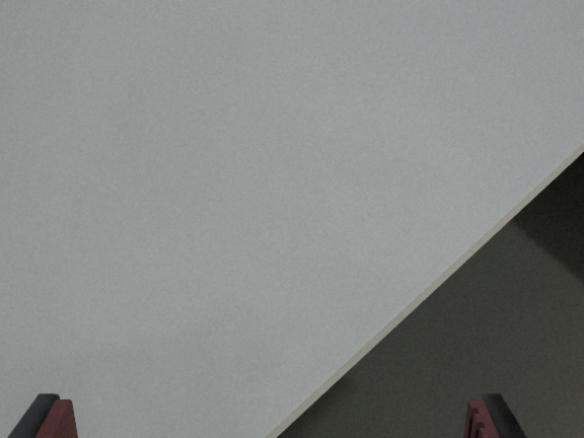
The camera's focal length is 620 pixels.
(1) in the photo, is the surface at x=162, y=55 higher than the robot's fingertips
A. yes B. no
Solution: A.
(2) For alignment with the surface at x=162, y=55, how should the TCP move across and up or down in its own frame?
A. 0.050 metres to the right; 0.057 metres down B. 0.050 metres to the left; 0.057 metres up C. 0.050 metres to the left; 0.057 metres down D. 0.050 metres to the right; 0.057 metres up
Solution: B.
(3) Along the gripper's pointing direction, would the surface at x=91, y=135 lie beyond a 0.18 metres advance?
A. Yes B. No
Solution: B.
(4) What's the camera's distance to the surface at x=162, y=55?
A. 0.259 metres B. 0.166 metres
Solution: A.
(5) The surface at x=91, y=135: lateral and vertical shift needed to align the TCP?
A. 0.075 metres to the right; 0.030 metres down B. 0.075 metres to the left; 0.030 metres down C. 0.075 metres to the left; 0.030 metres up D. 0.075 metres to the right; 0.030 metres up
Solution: C.
